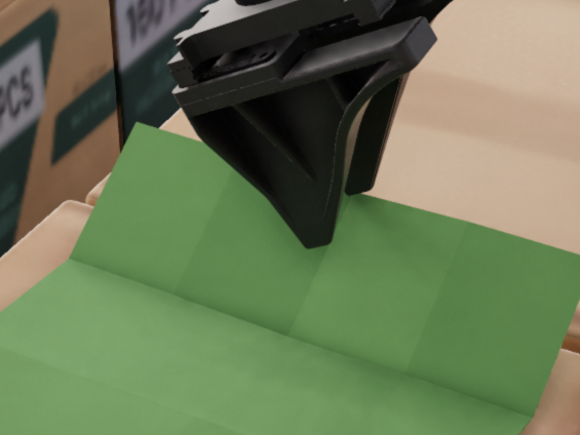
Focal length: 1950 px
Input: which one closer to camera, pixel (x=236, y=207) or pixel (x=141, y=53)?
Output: Pixel (x=236, y=207)
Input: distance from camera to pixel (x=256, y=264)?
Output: 77.0 cm
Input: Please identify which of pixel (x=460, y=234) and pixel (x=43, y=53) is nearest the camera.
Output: Pixel (x=460, y=234)
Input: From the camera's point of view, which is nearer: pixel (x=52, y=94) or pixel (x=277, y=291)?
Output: Pixel (x=277, y=291)
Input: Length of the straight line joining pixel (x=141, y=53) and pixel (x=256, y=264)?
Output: 120.8 cm
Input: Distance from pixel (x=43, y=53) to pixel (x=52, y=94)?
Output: 4.9 cm
